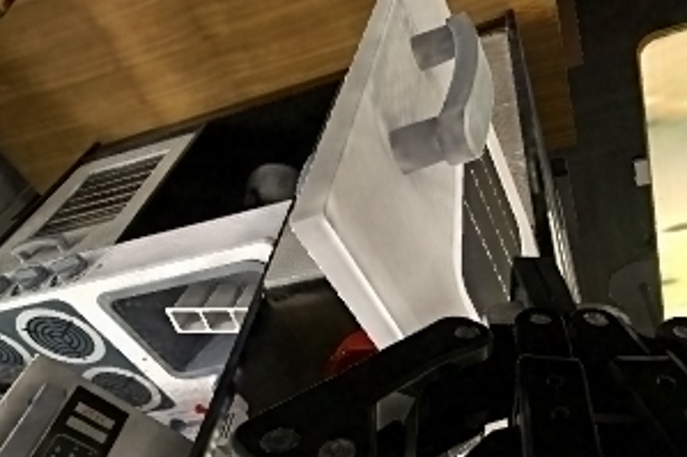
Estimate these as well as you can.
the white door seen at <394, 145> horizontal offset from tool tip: left: 4.2 centimetres
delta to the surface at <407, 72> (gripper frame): left: 4.0 centimetres, up: 6.0 centimetres, forward: 6.6 centimetres
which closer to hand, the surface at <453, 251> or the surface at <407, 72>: the surface at <453, 251>
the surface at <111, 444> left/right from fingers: left: 28.3 centimetres
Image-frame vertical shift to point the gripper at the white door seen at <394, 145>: up
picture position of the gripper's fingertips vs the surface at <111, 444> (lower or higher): higher
